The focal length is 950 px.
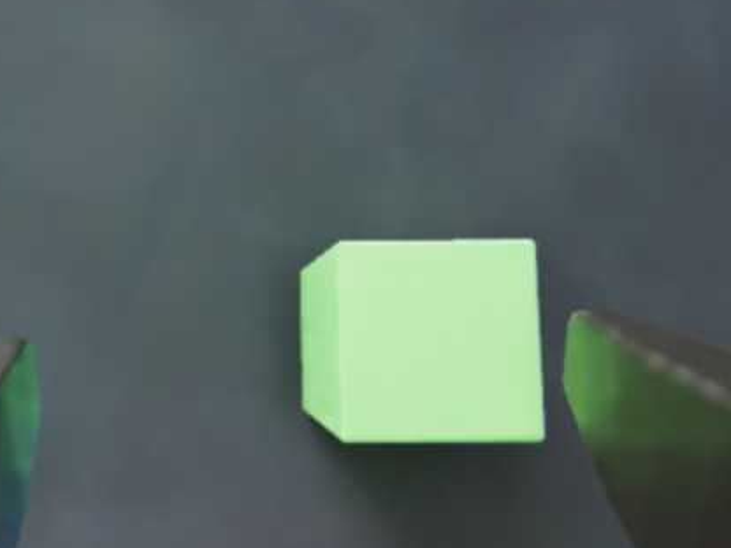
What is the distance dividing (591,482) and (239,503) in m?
0.07

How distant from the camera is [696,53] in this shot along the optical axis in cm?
21.2

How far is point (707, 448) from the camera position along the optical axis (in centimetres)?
9.0

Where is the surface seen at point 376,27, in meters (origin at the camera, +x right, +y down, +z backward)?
(0.002, -0.052, -0.202)

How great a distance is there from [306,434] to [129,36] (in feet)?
0.30

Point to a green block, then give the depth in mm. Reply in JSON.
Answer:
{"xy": [471, 371], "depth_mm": 139}

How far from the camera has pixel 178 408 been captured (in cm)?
19.0

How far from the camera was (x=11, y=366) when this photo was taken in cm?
9.5

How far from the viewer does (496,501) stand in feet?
0.65

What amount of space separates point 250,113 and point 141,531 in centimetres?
8.8

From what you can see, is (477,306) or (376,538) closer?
(477,306)

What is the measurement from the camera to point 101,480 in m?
0.19

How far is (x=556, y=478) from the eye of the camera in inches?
7.92

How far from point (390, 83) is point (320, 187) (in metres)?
0.03

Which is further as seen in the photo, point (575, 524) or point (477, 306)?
point (575, 524)

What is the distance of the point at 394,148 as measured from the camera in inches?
7.90

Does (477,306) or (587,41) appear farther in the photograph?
(587,41)

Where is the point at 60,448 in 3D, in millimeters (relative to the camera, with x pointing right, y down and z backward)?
(-62, 36, -186)
